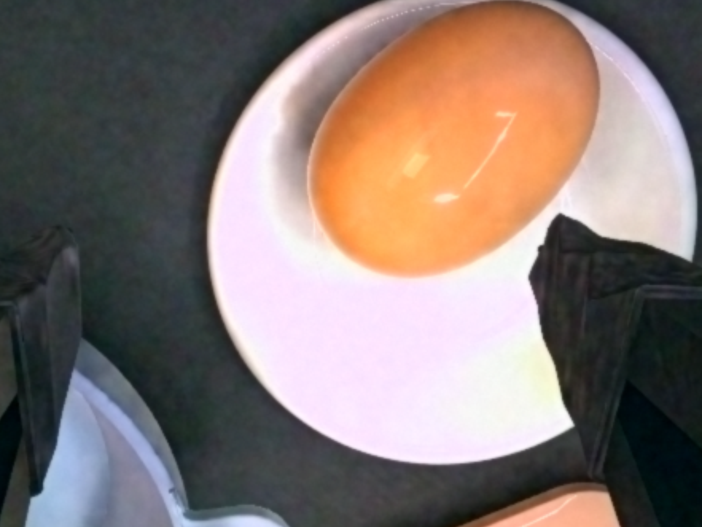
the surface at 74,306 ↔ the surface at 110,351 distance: 13.0 centimeters
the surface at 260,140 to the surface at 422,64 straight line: 4.2 centimeters
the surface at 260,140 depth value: 25.1 centimeters
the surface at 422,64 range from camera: 22.4 centimeters
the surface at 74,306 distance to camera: 14.2 centimeters
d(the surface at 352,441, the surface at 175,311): 4.7 centimeters
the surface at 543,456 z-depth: 29.0 centimeters
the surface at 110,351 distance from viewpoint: 27.0 centimeters
